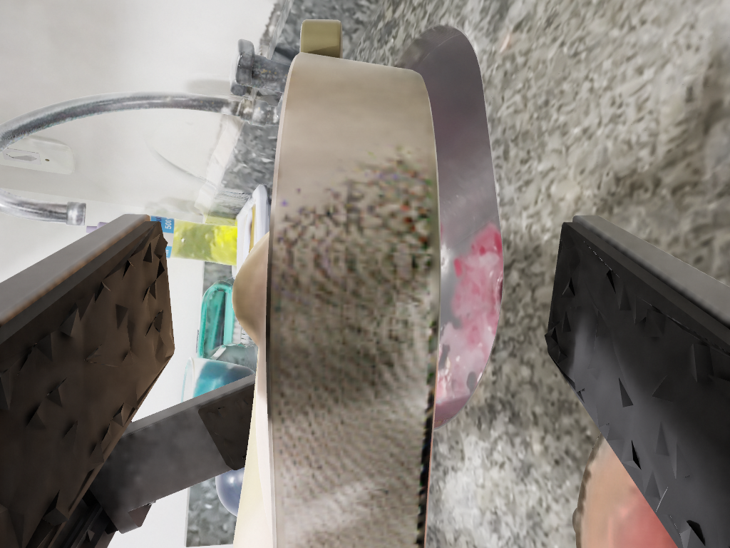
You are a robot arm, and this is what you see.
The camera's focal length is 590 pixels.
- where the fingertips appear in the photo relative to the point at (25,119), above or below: below
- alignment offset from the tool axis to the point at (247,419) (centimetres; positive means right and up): [-3.2, -6.2]
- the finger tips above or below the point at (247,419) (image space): above
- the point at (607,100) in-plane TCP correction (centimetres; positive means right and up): [11.1, 1.9]
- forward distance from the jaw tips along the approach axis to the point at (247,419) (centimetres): 5.7
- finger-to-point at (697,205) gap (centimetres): 17.6
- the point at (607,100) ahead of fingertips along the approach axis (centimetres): 18.6
